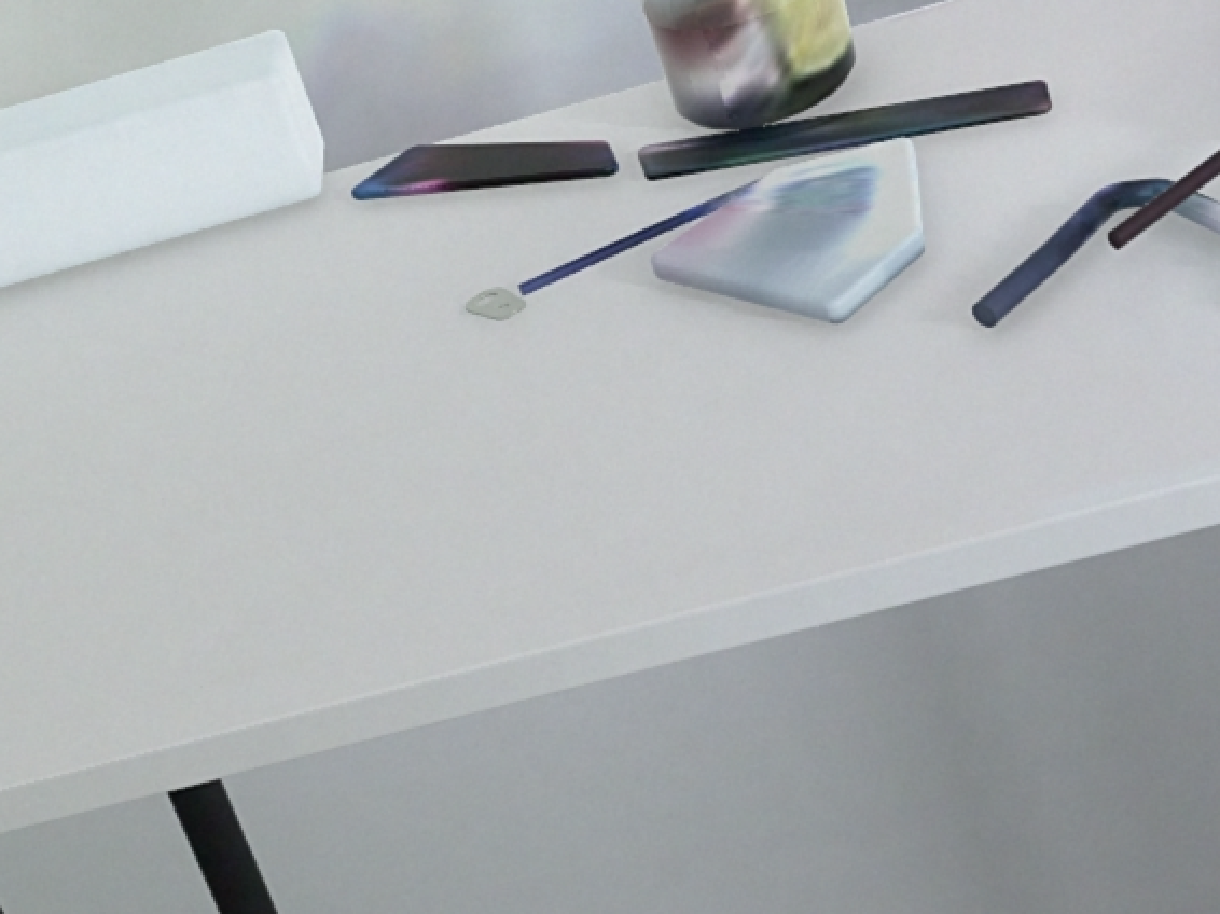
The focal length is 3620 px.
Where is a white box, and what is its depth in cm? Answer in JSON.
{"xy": [85, 190], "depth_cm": 133.3}
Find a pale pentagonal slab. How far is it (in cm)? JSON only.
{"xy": [833, 208], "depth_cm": 119.9}
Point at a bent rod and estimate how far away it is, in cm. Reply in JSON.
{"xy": [1093, 220], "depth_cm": 114.5}
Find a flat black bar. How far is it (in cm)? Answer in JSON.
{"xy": [505, 169], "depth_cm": 130.9}
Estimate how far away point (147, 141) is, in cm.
132.5
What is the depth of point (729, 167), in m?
1.27
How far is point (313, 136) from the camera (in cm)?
135.6
